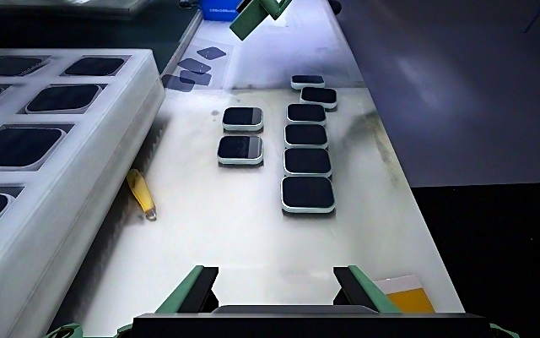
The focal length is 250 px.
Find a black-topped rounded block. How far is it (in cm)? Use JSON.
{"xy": [308, 156], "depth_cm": 25.0}
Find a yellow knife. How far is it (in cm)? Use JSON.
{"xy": [144, 193], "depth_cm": 22.7}
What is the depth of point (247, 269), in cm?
18.8
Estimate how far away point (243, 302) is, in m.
0.173
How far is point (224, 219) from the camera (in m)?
0.217
